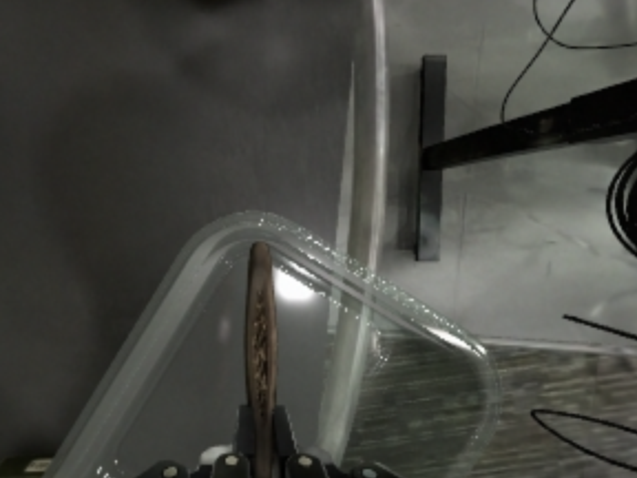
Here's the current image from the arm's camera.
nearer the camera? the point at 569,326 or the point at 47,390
Going with the point at 47,390.

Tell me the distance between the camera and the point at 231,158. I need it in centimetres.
16.4 centimeters from the camera.

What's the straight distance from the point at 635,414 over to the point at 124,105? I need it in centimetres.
Roughly 172.9 centimeters.

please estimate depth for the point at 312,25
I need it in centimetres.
Looks like 16.7 centimeters.

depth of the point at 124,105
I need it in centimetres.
Maybe 14.8 centimeters.

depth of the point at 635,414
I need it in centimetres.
137.8 centimeters or so.

